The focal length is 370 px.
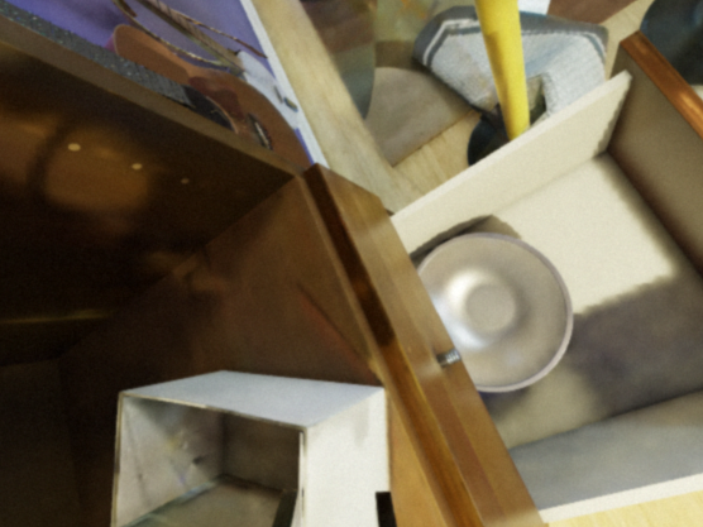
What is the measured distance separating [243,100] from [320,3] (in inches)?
45.53

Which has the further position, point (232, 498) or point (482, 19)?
point (482, 19)

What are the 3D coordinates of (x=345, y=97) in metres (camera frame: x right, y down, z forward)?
(-0.024, -0.710, 1.571)

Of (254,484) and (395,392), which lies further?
(254,484)

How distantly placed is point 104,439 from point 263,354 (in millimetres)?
224

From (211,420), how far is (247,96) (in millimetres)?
790

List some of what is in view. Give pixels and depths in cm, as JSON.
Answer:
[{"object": "wooden furniture", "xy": [410, 315], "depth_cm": 29.2}, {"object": "yellow post", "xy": [496, 30], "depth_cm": 61.6}]

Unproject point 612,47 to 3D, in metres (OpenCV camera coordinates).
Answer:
(0.803, -0.665, 1.128)

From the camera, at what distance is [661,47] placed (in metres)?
1.042

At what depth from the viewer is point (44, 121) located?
0.539ft

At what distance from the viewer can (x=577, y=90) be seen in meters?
0.959

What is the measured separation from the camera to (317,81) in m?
1.646

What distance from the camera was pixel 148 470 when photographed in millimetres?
241

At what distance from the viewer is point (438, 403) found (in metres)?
0.251

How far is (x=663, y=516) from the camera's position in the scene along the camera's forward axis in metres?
1.021

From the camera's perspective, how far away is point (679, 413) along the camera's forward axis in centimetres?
39.4

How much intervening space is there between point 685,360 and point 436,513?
39.9 cm

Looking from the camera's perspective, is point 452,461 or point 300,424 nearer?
point 300,424
